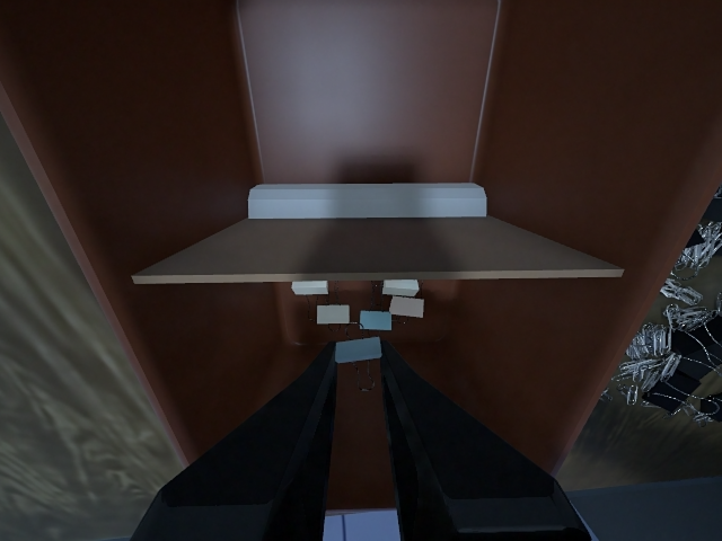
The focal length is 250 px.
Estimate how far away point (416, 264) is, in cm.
6.9
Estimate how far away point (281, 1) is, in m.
0.10
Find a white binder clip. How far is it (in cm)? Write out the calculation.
Location: (332, 315)
Opposite edges: (317, 317), (349, 317)
Size in pixels = 349 − 317 = 32 px
Real size ≈ 2.0 cm
Depth = focal length × real size / size in pixels = 250 × 2.0 / 32 = 15.6 cm
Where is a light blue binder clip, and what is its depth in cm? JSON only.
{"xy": [343, 349], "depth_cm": 10.8}
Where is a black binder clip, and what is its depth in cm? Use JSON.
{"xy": [663, 391], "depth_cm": 19.9}
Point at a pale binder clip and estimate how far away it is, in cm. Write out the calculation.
Location: (404, 303)
Opposite edges: (390, 305), (422, 306)
Size in pixels = √((422 − 390)² + (306 − 305)²) = 32 px
Real size ≈ 2.1 cm
Depth = focal length × real size / size in pixels = 250 × 2.1 / 32 = 16.4 cm
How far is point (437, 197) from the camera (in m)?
0.12
